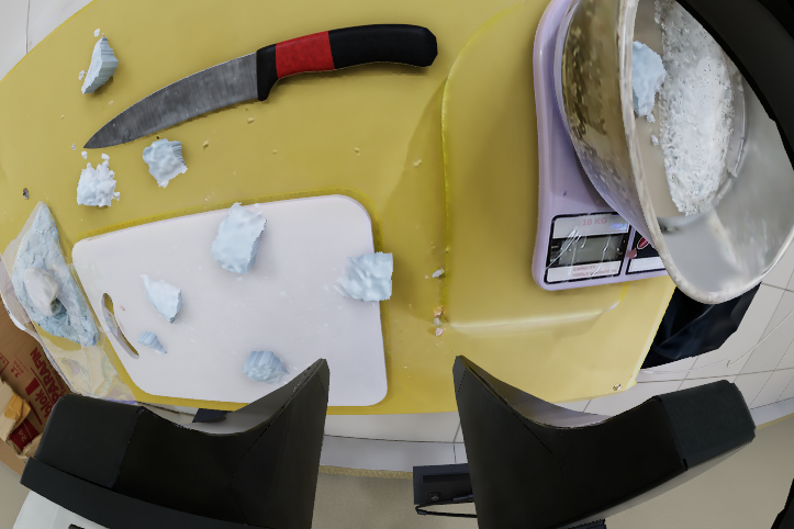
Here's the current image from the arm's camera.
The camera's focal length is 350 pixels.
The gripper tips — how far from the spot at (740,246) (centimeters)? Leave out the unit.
24.2
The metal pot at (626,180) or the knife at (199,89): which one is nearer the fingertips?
metal pot
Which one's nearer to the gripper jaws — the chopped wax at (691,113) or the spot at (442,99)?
spot at (442,99)
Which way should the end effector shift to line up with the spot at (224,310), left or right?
left
